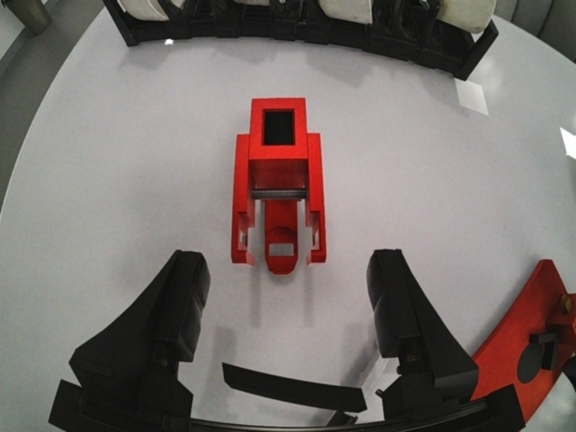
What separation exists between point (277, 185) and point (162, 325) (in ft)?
0.343

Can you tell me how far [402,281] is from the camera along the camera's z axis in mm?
103

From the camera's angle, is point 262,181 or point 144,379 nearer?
point 144,379

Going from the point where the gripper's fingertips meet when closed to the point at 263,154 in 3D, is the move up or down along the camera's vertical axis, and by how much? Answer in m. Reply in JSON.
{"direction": "up", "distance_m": 0.052}

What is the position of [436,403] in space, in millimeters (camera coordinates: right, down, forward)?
(47, 59, 64)

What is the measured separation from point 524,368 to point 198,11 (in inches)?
18.65

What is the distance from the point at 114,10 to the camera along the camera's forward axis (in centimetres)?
18.9

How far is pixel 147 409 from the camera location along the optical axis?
62 mm

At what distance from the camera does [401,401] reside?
0.066m

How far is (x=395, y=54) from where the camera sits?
0.228 m

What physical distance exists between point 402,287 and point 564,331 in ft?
0.694

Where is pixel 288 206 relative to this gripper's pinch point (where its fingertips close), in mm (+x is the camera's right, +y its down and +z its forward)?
(1, -29, 65)

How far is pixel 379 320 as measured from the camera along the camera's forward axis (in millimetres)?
96

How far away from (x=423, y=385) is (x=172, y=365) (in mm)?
88

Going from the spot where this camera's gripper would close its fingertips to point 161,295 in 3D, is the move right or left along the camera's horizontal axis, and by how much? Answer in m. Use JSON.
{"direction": "left", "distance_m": 0.047}

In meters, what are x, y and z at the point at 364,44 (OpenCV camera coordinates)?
(0.075, -0.167, 0.225)

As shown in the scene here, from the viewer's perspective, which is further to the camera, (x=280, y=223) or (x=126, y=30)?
(x=126, y=30)

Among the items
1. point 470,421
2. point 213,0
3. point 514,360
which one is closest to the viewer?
point 470,421

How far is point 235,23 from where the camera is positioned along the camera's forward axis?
0.220 metres

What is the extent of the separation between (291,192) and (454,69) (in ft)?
0.779

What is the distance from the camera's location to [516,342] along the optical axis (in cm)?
15.8

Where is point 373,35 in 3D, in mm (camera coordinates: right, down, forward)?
(80, -170, 212)

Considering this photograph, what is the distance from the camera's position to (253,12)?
0.820 ft

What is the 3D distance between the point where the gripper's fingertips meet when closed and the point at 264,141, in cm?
6.3

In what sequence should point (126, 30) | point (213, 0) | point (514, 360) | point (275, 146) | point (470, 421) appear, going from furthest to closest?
1. point (126, 30)
2. point (213, 0)
3. point (514, 360)
4. point (275, 146)
5. point (470, 421)

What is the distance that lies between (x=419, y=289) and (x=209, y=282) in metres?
0.091

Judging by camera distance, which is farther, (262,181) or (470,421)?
(262,181)
